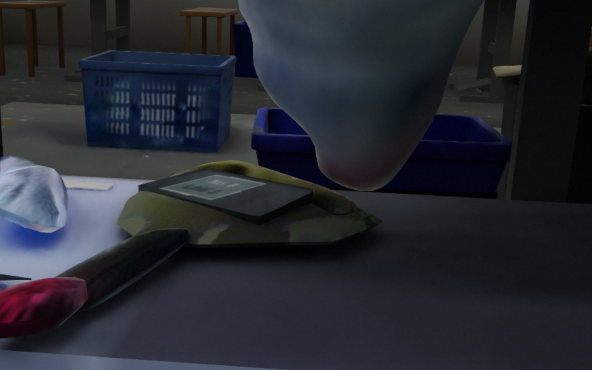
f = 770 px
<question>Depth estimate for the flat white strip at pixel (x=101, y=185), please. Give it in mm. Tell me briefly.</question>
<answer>682 millimeters.</answer>
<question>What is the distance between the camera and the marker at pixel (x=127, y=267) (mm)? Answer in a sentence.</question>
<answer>That's 448 millimeters.</answer>
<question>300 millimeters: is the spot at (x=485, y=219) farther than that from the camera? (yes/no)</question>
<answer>yes</answer>
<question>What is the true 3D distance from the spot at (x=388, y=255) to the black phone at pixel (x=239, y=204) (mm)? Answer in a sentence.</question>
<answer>I'd say 115 millimeters.</answer>
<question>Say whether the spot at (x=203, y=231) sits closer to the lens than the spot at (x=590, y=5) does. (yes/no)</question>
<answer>yes</answer>
